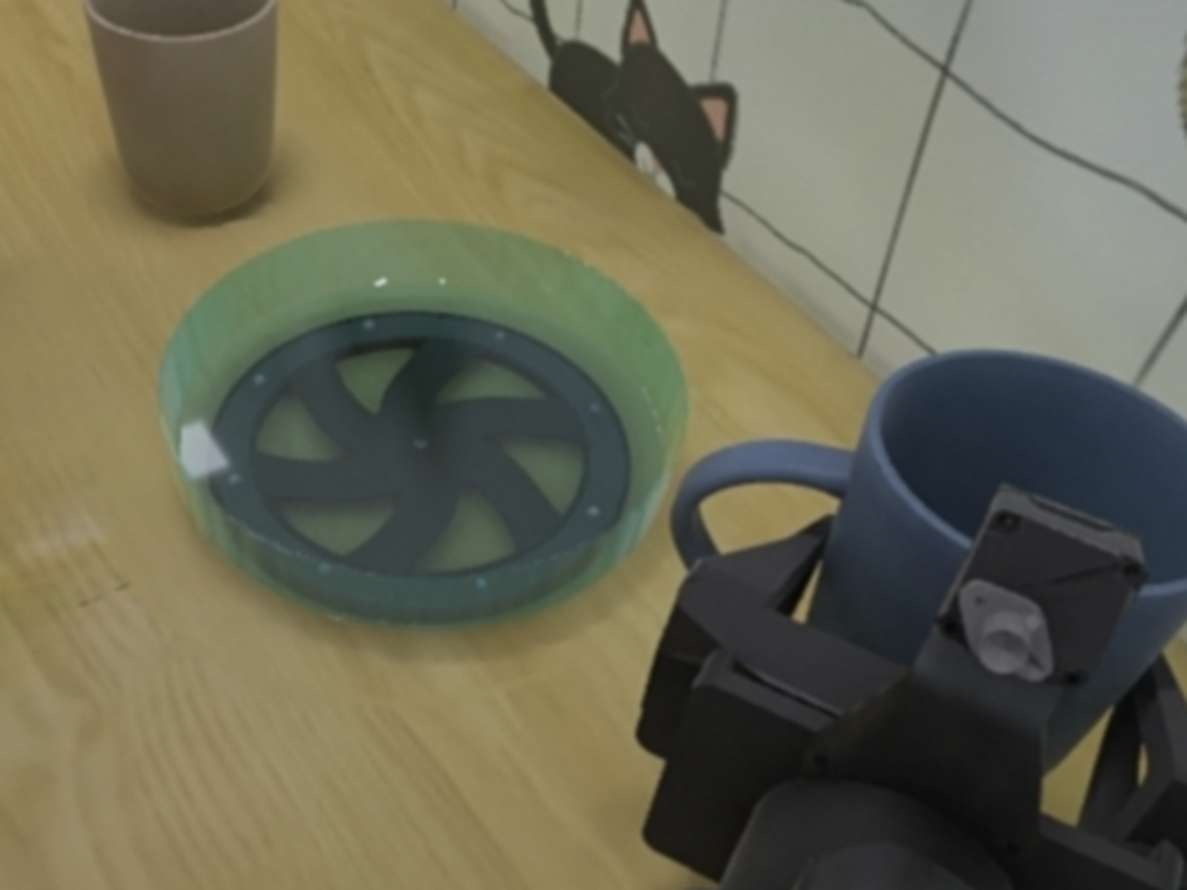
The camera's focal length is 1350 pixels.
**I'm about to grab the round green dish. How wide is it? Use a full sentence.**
The real width of the round green dish is roughly 21.2 centimetres.

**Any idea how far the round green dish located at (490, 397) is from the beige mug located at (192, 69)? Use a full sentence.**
The direct distance between the round green dish located at (490, 397) and the beige mug located at (192, 69) works out to 19.7 centimetres.

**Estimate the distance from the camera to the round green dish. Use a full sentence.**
The scene depth at the round green dish is 56.8 centimetres.

